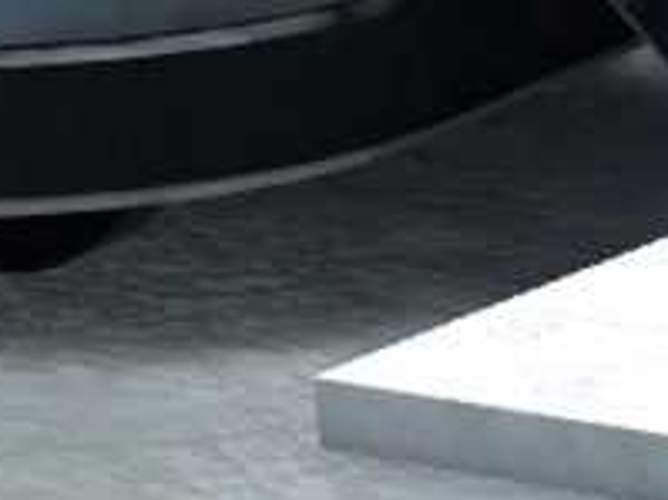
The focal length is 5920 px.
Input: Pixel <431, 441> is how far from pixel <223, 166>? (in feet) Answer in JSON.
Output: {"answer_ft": 0.5}
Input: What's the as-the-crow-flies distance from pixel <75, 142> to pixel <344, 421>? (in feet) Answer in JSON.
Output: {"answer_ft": 0.4}
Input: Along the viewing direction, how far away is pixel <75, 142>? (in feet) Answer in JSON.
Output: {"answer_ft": 5.7}
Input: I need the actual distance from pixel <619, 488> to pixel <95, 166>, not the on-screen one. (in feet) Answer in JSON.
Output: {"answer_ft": 0.7}
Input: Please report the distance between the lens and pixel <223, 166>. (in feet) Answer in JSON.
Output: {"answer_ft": 5.8}
